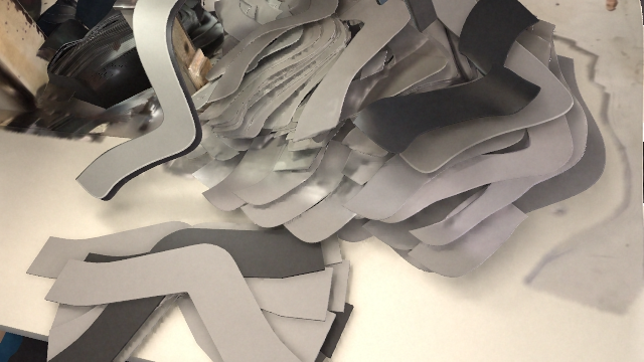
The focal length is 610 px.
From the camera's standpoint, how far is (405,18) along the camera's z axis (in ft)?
2.253

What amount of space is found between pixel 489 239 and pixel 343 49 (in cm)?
27.3

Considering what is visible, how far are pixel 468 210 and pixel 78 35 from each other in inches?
26.30

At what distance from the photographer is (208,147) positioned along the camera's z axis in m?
0.786

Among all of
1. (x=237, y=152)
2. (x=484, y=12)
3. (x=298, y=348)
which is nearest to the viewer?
(x=298, y=348)

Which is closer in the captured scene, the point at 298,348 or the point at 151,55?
the point at 298,348

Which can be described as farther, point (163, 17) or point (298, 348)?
point (163, 17)

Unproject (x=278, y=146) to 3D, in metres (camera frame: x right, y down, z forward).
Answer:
(-0.052, -0.041, 0.720)

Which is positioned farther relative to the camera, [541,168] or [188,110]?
[188,110]

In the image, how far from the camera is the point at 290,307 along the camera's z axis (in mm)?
630

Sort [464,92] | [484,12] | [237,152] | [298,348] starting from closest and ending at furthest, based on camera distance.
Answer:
[298,348]
[464,92]
[484,12]
[237,152]

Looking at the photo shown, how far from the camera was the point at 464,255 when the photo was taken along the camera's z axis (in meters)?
0.604

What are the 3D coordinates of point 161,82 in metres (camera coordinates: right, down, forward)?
(-0.180, -0.110, 0.680)

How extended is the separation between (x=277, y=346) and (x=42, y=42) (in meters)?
0.624

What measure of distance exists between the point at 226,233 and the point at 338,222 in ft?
0.437

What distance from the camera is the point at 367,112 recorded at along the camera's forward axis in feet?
2.076

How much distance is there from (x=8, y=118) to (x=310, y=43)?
0.514m

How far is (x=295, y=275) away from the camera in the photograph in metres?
0.646

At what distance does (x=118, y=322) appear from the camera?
0.664 metres

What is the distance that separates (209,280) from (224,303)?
0.116ft

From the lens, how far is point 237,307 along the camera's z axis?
25.10 inches

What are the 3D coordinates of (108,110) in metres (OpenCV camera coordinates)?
(-0.314, -0.104, 0.888)

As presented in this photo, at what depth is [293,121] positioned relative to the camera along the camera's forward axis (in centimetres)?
70.2
